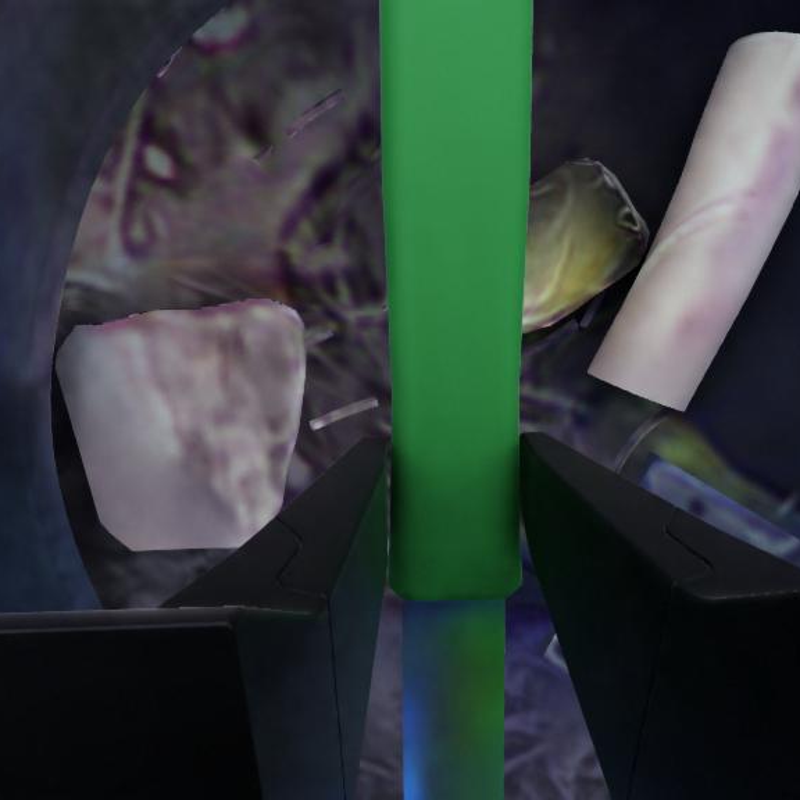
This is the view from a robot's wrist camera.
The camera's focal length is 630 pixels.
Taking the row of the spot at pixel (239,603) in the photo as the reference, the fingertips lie above it.
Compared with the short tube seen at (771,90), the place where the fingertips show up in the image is lower.
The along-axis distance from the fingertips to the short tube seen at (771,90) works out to 134mm.
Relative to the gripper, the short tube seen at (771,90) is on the right.
